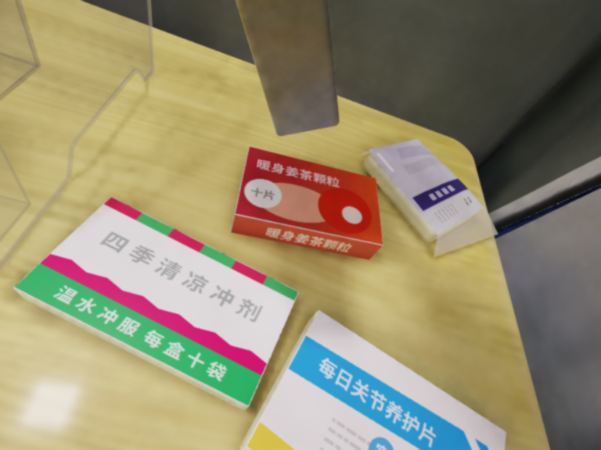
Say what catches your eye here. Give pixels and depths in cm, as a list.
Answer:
- white packet [393, 171]: 29.4 cm

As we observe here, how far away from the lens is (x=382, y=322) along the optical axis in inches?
9.12

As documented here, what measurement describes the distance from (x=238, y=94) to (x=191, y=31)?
0.11 meters

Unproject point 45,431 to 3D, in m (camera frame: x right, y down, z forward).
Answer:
(-0.116, 0.094, 0.153)

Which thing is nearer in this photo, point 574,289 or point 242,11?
point 242,11

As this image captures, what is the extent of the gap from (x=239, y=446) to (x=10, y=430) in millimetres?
103

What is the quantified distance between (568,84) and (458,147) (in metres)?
0.11

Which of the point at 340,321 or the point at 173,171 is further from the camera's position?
the point at 173,171

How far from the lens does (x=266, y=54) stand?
91 millimetres

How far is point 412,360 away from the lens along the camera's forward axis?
0.22 m

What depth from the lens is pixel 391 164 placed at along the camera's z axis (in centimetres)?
29.7

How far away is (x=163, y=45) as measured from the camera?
33.4cm

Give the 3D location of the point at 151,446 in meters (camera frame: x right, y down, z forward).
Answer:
(-0.071, 0.106, 0.160)

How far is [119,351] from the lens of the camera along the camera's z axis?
17.8 cm

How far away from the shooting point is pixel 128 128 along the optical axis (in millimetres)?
263

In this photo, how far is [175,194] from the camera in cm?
24.2

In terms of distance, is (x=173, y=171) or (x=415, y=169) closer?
(x=173, y=171)

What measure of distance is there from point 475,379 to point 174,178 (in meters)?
0.26
